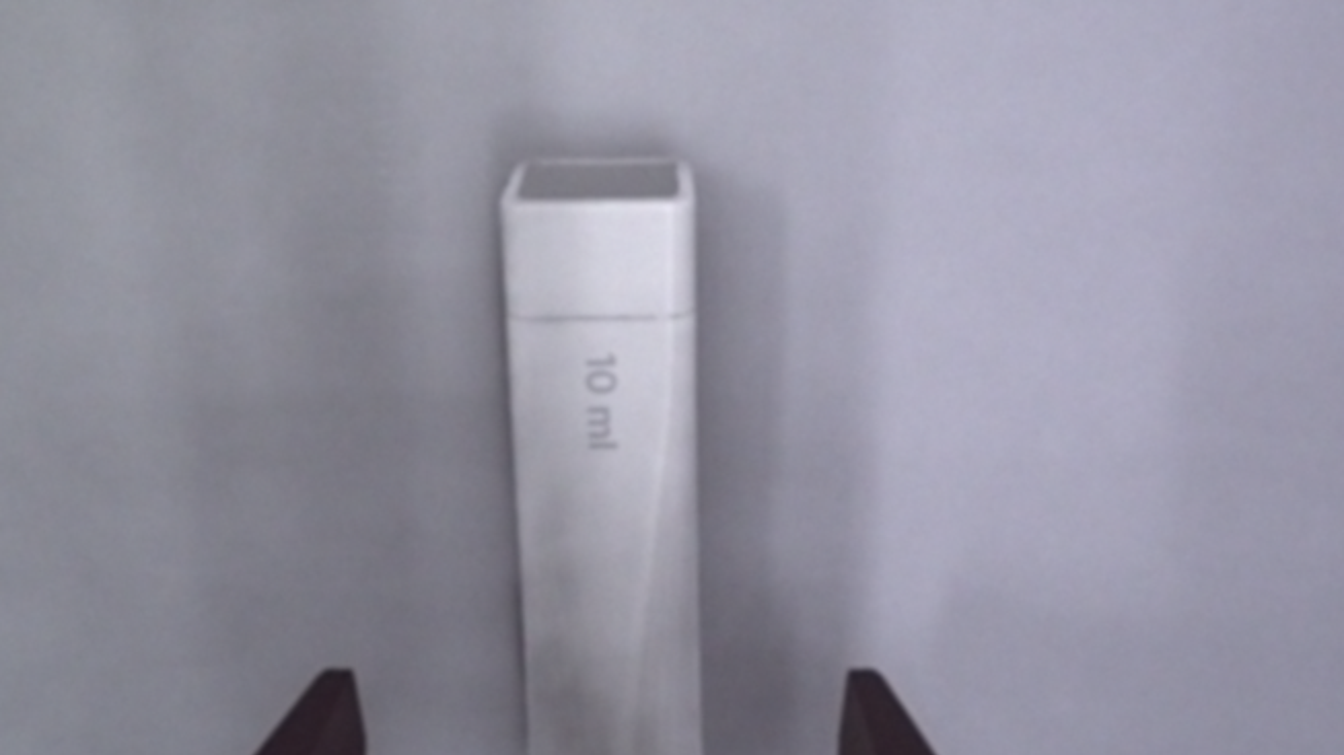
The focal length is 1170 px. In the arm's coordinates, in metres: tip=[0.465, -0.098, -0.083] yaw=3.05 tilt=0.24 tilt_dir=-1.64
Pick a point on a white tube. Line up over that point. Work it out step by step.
White tube: at (606, 371)
Where the gripper would land: (603, 671)
Error right in the picture: about 0.001 m
Error up in the picture: about 0.035 m
Picture right, in the arm's axes = (cos(yaw), sin(yaw)) = (cos(3.05), sin(3.05)) = (-0.996, 0.091)
Picture up, in the arm's axes = (-sin(yaw), cos(yaw)) = (-0.091, -0.996)
Move = error right * picture right + error up * picture up = 0.001 * (-0.996, 0.091) + 0.035 * (-0.091, -0.996) = (-0.004, -0.035) m
Goal = tip + move = (0.465, -0.098) + (-0.004, -0.035) = (0.461, -0.133) m
Distance to move = sqrt((-0.004)^2 + (-0.035)^2) = 0.035 m
Already lined up (within 0.02 m)? 0.035 >= 0.02, so no
